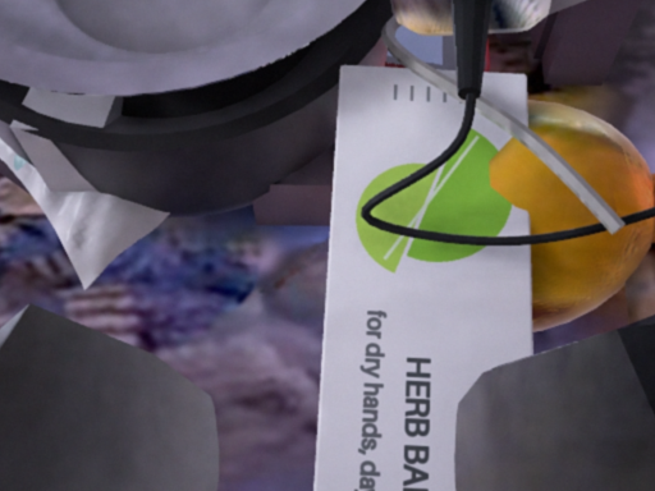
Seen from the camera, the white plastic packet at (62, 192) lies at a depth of 24.5 centimetres.
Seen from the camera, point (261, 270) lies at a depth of 26.7 centimetres.
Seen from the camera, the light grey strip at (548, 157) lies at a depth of 18.2 centimetres.
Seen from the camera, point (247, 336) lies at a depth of 25.9 centimetres.
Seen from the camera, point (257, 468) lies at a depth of 24.6 centimetres.
